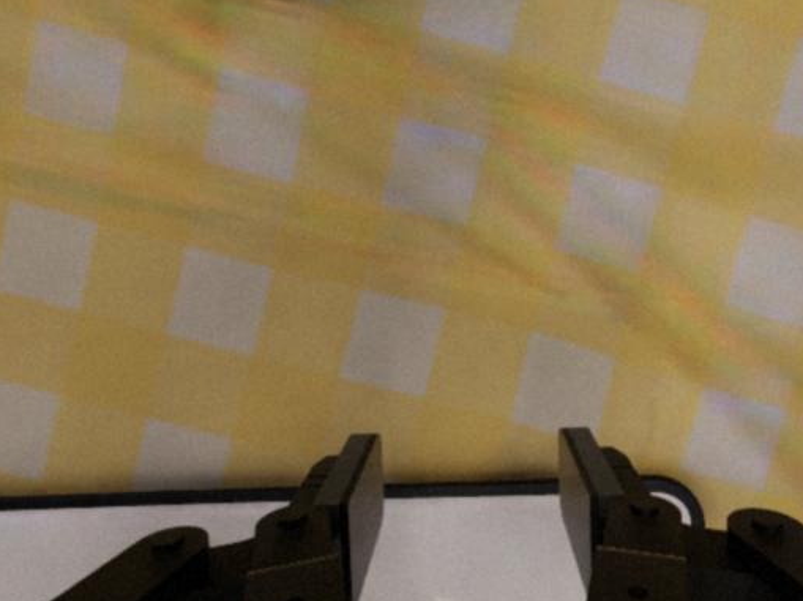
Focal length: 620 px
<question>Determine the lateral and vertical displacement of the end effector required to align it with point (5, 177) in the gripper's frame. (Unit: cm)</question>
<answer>13.9 left, 7.2 up</answer>
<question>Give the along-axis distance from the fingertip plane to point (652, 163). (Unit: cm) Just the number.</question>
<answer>4.2</answer>
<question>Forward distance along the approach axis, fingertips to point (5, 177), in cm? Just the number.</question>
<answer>4.5</answer>
